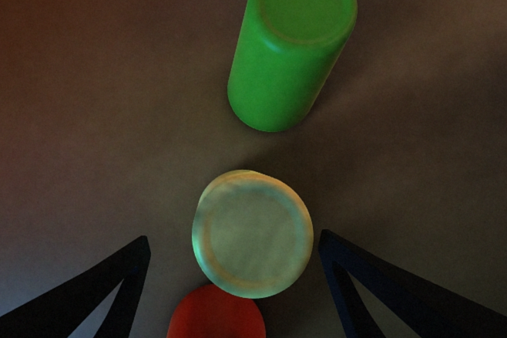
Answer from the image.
Q: How much more forward travel do the fingers need to be level with the green plastic cup near (288, 45)? Use centimeters. Just the number.
A: 3.4
Q: In which direction and by how much should the end effector translate sideways to align with the spot at pixel (297, 89)? Use centimeters.
A: 3.9 right
Q: Before approaching the green plastic cup near (288, 45), how far must I move horizontally and vertically to be lined up? Use centimeters.
A: 2.6 right and 9.1 up
Q: Measured only along the gripper's pointing direction, how far away from the fingertips is the spot at pixel (297, 89)? Use centimeters. Just the number.
A: 5.3
Q: How far is the spot at pixel (151, 283) displaced vertically from the end effector's aim, in the end effector frame? Use centimeters.
A: 7.8 down
Q: Test item: indicate whether the spot at pixel (4, 183) is located left or right of the gripper.
A: left
Q: How far in front of the tool tip does the spot at pixel (151, 283) sit along the tool axis, ignoring sideways offset? Use centimeters. Just the number.
A: 3.2
